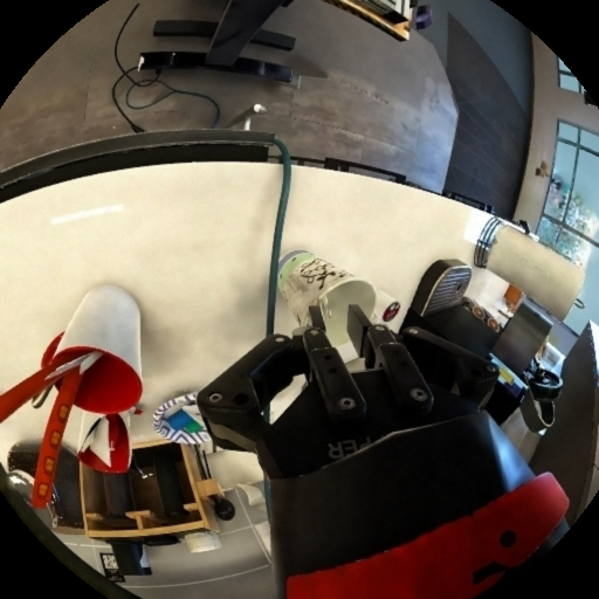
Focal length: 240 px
**The beige cylinder at <562, 276> or the red-orange stick packet at <57, 418>, farther from camera?**
beige cylinder

**Camera-to-blue cable at <287, 188> range in centimetres?**
22.6

**Is the drip tray at <434, 275> in excess of 70 centimetres from the lens?**
No.

**How much distance separates the camera from the point at <500, 264> in centimetres?**
49.6

**how far away is the point at <156, 289> from the camera in this shot
Report lengths in centimetres.**
24.7

